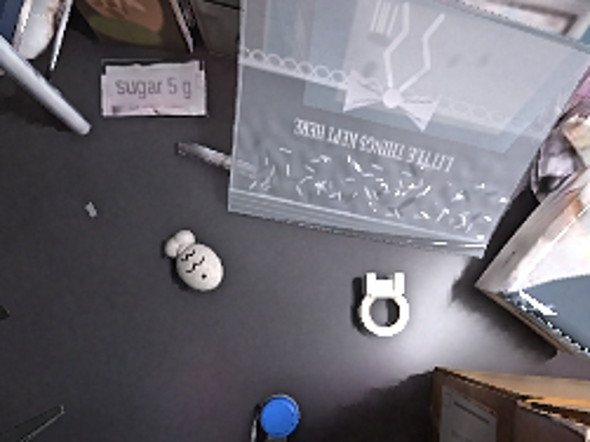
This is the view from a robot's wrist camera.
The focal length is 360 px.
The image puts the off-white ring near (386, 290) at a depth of 27.6 centimetres.
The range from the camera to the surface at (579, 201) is 24.7 centimetres.
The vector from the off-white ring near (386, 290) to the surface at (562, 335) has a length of 12.7 centimetres.
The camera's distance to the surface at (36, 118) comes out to 33.8 centimetres.
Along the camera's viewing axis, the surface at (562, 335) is 23.3 centimetres out.
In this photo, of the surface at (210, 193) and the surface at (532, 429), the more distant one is the surface at (210, 193).
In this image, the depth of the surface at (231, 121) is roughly 33.6 centimetres.
